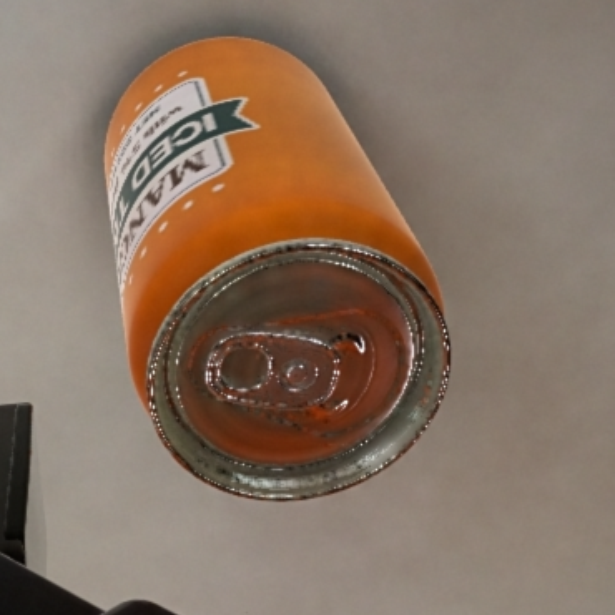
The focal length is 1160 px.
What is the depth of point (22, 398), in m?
0.32
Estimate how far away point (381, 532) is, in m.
0.36
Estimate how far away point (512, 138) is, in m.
0.29
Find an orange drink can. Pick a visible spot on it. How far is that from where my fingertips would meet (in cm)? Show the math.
Where the fingertips would meet: at (329, 404), depth: about 17.1 cm
Orange drink can: at (238, 168), depth: about 20.3 cm
Ahead = object depth - fingertip depth = 20.3 - 17.1 = 3.2 cm
Right of the fingertips: about -1.2 cm
Down from the fingertips: about -4.1 cm
Total distance = sqrt(ahead^2 + right^2 + down^2) = sqrt(3.2^2 + (-1.2)^2 + (-4.1)^2) = 5.3 cm
